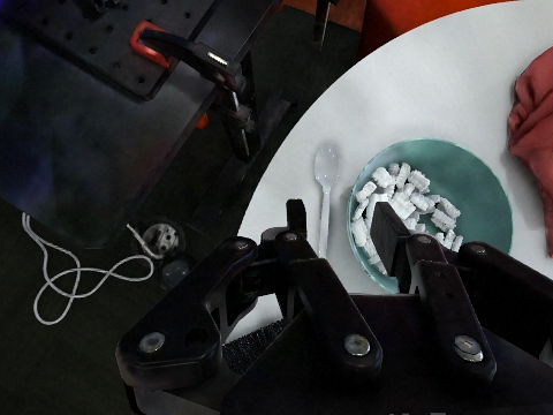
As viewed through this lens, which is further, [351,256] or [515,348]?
[351,256]

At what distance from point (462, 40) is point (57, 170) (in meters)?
0.491

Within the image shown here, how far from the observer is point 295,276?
98 mm

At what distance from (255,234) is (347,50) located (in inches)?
42.26

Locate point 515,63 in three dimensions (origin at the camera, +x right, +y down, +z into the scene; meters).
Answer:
(0.315, -0.189, 0.416)

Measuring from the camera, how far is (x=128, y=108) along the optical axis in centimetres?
31.6

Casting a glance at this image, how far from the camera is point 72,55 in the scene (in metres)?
0.314

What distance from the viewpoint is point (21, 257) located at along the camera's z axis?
110.8 centimetres

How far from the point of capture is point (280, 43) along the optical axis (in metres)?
1.212

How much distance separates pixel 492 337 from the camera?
83 millimetres

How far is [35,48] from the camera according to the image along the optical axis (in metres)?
0.322

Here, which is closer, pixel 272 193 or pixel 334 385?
pixel 334 385

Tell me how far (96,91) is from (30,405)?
118.3cm

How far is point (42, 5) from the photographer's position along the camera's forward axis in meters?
0.313

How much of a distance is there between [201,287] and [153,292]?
1102mm

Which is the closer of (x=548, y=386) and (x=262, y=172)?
(x=548, y=386)

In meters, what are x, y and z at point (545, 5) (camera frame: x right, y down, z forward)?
(0.366, -0.274, 0.427)

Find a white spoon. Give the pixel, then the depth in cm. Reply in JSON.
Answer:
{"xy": [330, 161], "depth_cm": 39.2}
